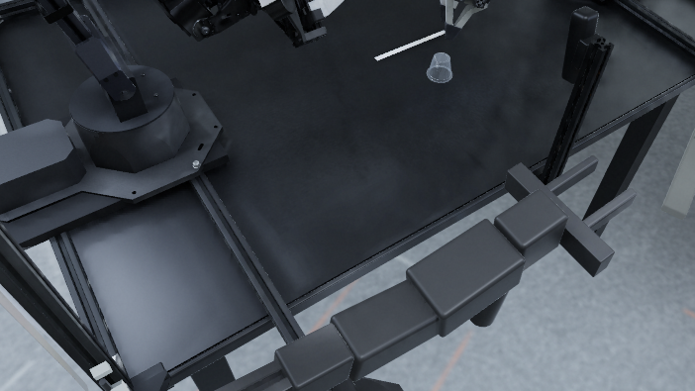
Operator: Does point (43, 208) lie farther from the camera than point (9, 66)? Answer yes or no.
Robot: no
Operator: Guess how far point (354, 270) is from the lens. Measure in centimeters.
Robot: 73.1
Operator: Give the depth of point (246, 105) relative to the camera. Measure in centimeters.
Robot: 91.2
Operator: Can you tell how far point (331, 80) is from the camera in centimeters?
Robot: 94.4
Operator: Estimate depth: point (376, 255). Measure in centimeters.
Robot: 74.3
